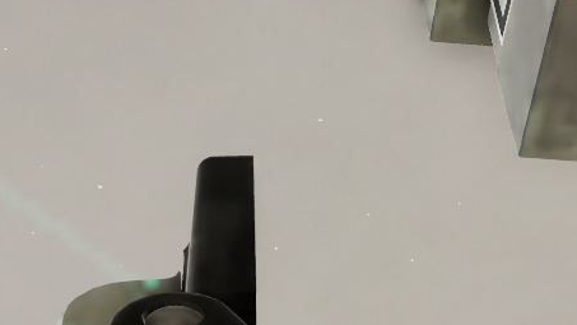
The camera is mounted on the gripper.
At what distance from the camera does the point at (19, 324) appear?

About 13.4 in.

Please report the distance between the lens and the point at (483, 221).

About 12.8 in.

What's the z-distance of the point at (249, 273) from the camera?

About 5.2 in.

camera to the point at (418, 138) distance pls

About 12.2 in.

i need the depth for the point at (47, 278)

About 13.1 in.

